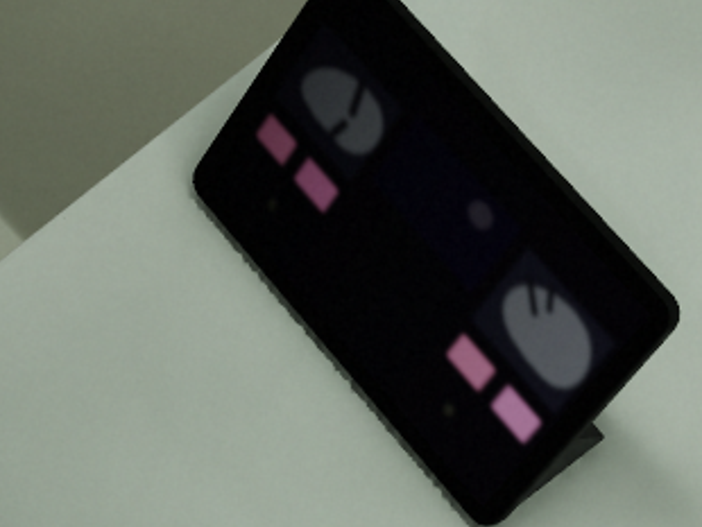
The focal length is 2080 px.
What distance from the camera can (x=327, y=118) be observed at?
954 mm

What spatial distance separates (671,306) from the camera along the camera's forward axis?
2.832 feet

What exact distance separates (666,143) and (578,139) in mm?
44

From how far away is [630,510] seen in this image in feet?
3.116

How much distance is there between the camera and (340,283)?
965 millimetres

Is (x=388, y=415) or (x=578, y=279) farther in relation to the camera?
(x=388, y=415)

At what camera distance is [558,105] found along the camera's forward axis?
103.5 centimetres

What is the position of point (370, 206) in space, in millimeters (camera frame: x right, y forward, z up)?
(9, 947, 26)

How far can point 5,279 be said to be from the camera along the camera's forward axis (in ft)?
3.280

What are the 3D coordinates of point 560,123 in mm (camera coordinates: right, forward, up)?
(104, 1031, 70)

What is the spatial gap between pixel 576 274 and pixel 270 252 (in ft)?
0.551

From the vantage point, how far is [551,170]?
0.890 metres

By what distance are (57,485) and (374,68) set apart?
0.239 meters

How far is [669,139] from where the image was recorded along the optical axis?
1.027 metres

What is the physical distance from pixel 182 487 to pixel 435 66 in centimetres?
22.5

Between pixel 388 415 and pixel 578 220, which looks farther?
pixel 388 415

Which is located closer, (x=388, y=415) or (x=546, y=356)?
(x=546, y=356)
